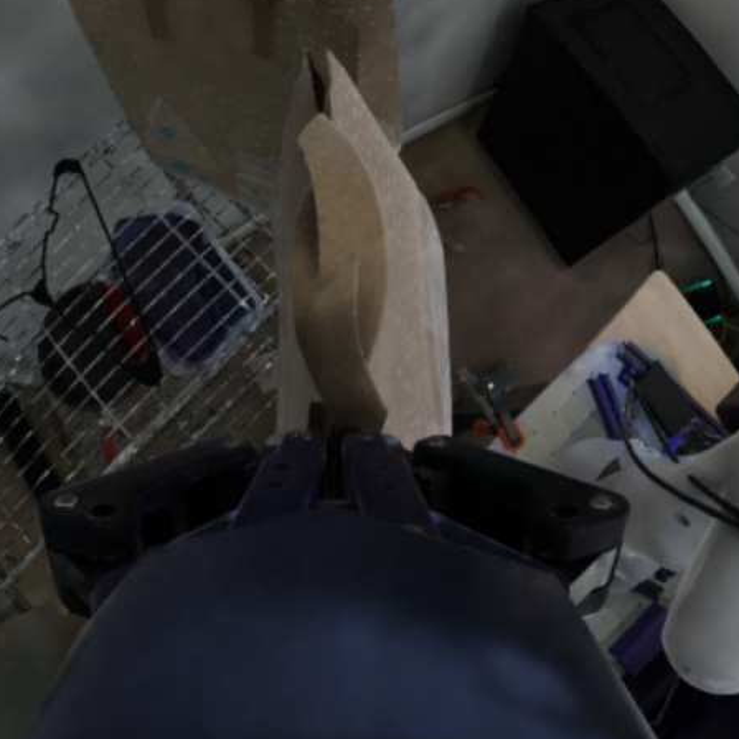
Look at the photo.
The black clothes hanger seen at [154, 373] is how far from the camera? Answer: 26.0 inches
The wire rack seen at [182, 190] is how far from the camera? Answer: 38.2 inches
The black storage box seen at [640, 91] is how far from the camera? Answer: 42.9 inches
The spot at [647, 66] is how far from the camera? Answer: 43.5 inches
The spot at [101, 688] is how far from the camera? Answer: 1.3 inches
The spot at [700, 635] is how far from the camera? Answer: 11.1 inches
